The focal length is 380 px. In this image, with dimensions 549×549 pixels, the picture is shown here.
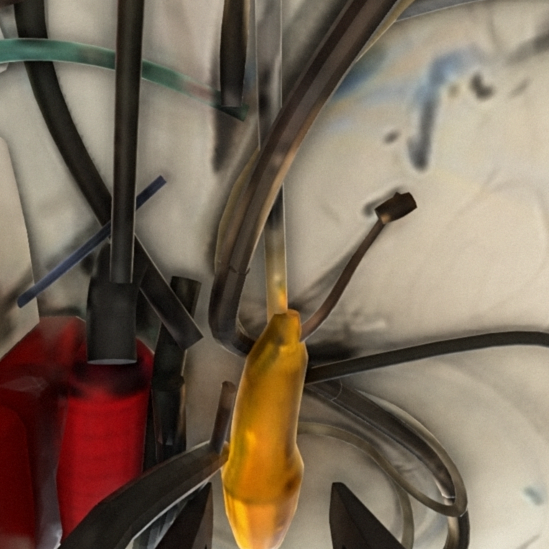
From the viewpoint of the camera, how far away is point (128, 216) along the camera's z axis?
6.4cm

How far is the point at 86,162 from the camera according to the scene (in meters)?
0.07

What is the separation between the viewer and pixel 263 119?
0.07m

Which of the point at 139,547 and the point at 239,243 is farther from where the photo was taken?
the point at 139,547

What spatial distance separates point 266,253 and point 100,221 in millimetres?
33

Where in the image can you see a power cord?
[289, 125]

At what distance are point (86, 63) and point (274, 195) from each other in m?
0.04

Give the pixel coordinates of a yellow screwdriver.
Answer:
(257, 517)

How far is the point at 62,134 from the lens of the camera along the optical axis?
71 mm

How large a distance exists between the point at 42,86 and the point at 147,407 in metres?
0.06

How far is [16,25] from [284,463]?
101mm

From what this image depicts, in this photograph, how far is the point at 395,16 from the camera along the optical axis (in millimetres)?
67

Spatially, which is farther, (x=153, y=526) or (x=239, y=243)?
(x=153, y=526)

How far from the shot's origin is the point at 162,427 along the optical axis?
0.07 meters

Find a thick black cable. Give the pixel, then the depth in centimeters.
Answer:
(116, 522), 4.5 centimeters

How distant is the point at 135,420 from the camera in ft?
0.25

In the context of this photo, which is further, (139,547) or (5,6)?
(139,547)

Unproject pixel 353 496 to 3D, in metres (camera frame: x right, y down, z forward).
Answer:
(0.020, 0.056, 0.092)

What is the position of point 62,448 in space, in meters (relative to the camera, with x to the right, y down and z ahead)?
(-0.044, 0.036, 0.073)

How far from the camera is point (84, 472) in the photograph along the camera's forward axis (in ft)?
0.24
